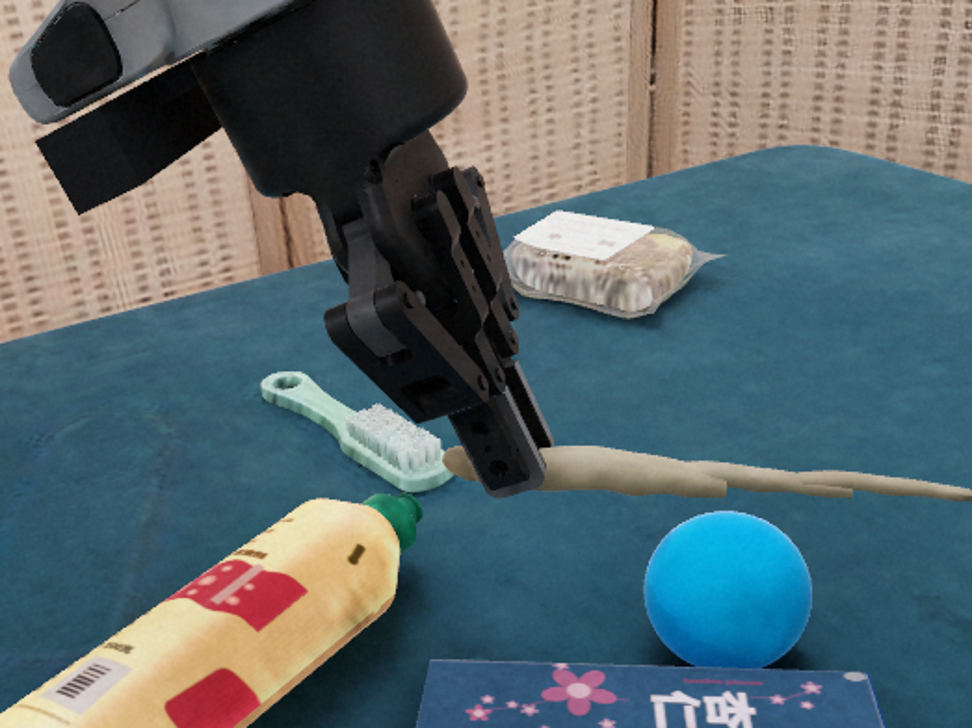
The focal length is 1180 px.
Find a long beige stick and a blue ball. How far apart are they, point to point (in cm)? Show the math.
Long beige stick: at (567, 467), depth ~ 40.9 cm
Blue ball: at (703, 580), depth ~ 43.7 cm
Offset in the image plane ~ 6.9 cm
Depth offset = 43.7 - 40.9 = 2.8 cm
Straight-line distance = sqrt(offset in the image plane**2 + depth offset**2) = sqrt(6.9**2 + 2.8**2) = 7.4 cm
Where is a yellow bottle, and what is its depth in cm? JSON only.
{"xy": [227, 621], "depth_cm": 43.8}
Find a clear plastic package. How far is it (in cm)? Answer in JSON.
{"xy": [556, 259], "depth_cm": 78.9}
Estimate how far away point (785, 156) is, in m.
1.035
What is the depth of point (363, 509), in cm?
50.2
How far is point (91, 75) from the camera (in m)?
0.354
